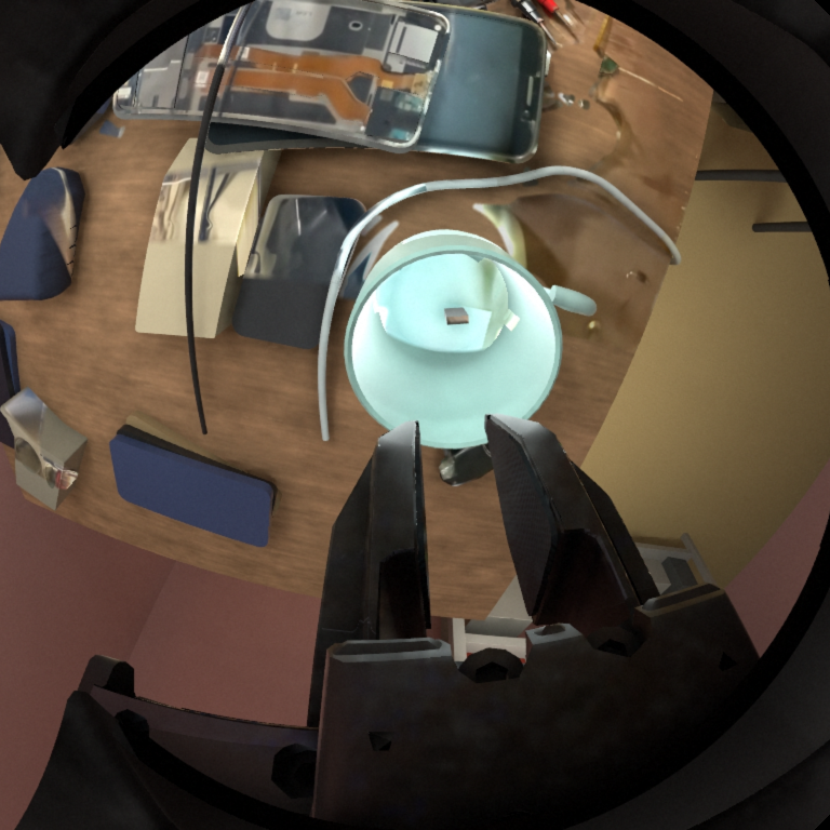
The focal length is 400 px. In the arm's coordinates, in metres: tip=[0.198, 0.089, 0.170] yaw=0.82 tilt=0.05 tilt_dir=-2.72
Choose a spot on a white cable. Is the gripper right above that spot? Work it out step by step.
White cable: at (672, 246)
Spot straight below the gripper: (434, 300)
Gap right in the picture ~ 0.148 m
Gap up in the picture ~ 0.033 m
Picture right, in the arm's axes = (cos(yaw), sin(yaw)) = (cos(0.82), sin(0.82)) = (0.682, 0.731)
Picture up, in the arm's axes = (-sin(yaw), cos(yaw)) = (-0.731, 0.682)
Move = gap right * picture right + gap up * picture up = 0.148 * (0.682, 0.731) + 0.033 * (-0.731, 0.682) = (0.077, 0.131) m
New position = tip + move = (0.198, 0.089) + (0.077, 0.131) = (0.275, 0.220) m
Distance to move = sqrt(0.077**2 + 0.131**2) = 0.152 m
Lined up (within 0.02 m)? 0.152 >= 0.02, so no
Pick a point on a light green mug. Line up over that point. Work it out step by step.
Light green mug: at (389, 347)
Spot straight below the gripper: (434, 300)
Gap right in the picture ~ -0.027 m
Gap up in the picture ~ -0.021 m
Picture right, in the arm's axes = (cos(yaw), sin(yaw)) = (cos(0.82), sin(0.82)) = (0.682, 0.731)
Picture up, in the arm's axes = (-sin(yaw), cos(yaw)) = (-0.731, 0.682)
Move = gap right * picture right + gap up * picture up = -0.027 * (0.682, 0.731) + (-0.021) * (-0.731, 0.682) = (-0.003, -0.034) m
New position = tip + move = (0.198, 0.089) + (-0.003, -0.034) = (0.195, 0.055) m
Distance to move = sqrt((-0.003)**2 + (-0.034)**2) = 0.034 m
Lined up before moving (within 0.02 m)? 0.034 >= 0.02, so no
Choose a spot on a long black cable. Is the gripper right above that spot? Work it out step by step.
Long black cable: at (190, 320)
Spot straight below the gripper: (434, 300)
Gap right in the picture ~ -0.117 m
Gap up in the picture ~ 0.020 m (measured parallel to the ground, though from here the point appears below the landing spot)
Picture right, in the arm's axes = (cos(yaw), sin(yaw)) = (cos(0.82), sin(0.82)) = (0.682, 0.731)
Picture up, in the arm's axes = (-sin(yaw), cos(yaw)) = (-0.731, 0.682)
Move = gap right * picture right + gap up * picture up = -0.117 * (0.682, 0.731) + 0.020 * (-0.731, 0.682) = (-0.094, -0.072) m
New position = tip + move = (0.198, 0.089) + (-0.094, -0.072) = (0.104, 0.017) m
Distance to move = sqrt((-0.094)**2 + (-0.072)**2) = 0.118 m
Lined up (within 0.02 m)? 0.118 >= 0.02, so no
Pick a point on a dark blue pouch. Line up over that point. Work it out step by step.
Dark blue pouch: at (44, 235)
Spot straight below the gripper: (434, 300)
Gap right in the picture ~ -0.233 m
Gap up in the picture ~ 0.093 m
Picture right, in the arm's axes = (cos(yaw), sin(yaw)) = (cos(0.82), sin(0.82)) = (0.682, 0.731)
Picture up, in the arm's axes = (-sin(yaw), cos(yaw)) = (-0.731, 0.682)
Move = gap right * picture right + gap up * picture up = -0.233 * (0.682, 0.731) + 0.093 * (-0.731, 0.682) = (-0.227, -0.107) m
New position = tip + move = (0.198, 0.089) + (-0.227, -0.107) = (-0.029, -0.018) m
Distance to move = sqrt((-0.227)**2 + (-0.107)**2) = 0.251 m
Lined up before moving (within 0.02 m)? 0.251 >= 0.02, so no
